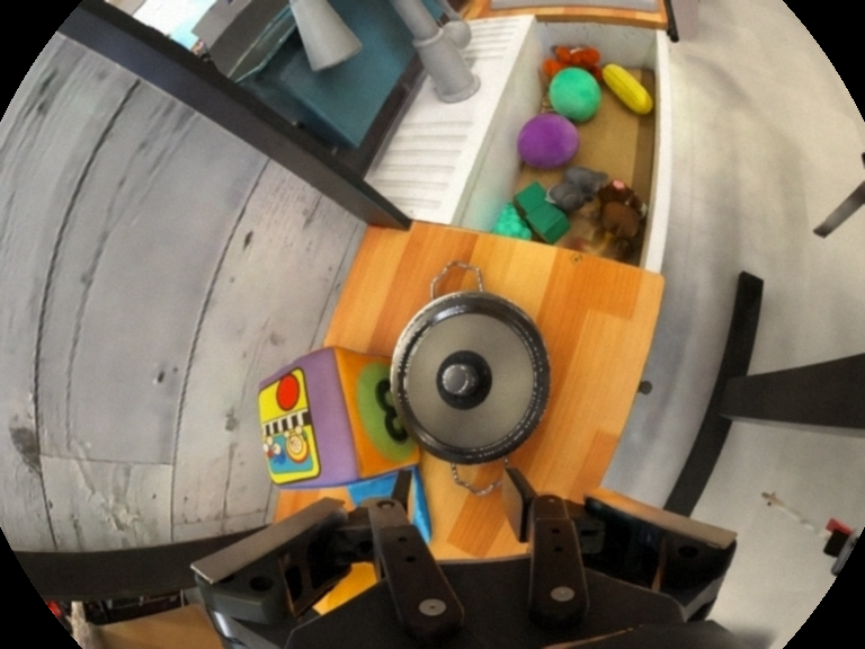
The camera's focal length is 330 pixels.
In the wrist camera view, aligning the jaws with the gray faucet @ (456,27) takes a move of 0.4 inches to the right and 14.6 inches up.
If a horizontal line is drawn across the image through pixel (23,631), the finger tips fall above it.
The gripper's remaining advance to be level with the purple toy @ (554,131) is 4.2 inches.
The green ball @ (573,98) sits 10.9 inches from the camera.
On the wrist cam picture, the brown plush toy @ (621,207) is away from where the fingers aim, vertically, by 7.2 inches up.
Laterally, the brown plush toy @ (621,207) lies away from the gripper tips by 5.7 inches to the right.
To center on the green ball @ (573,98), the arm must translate right.
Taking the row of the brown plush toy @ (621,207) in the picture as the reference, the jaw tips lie below it.
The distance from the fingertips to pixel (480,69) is 14.9 inches.
